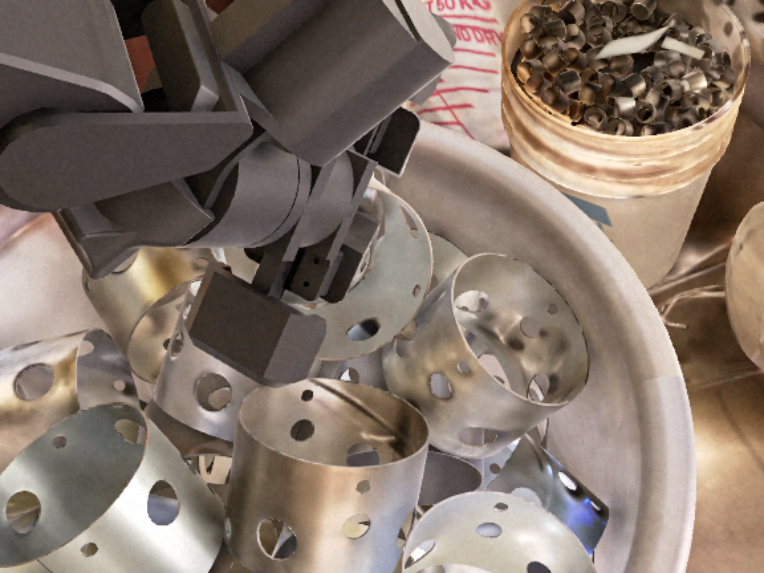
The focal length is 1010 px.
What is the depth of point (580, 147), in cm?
115.2
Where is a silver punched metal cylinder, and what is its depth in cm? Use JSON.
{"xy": [387, 285], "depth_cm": 61.9}
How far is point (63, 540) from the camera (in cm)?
57.0
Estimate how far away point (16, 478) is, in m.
0.548
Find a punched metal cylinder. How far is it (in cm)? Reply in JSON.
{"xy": [487, 272], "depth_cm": 63.1}
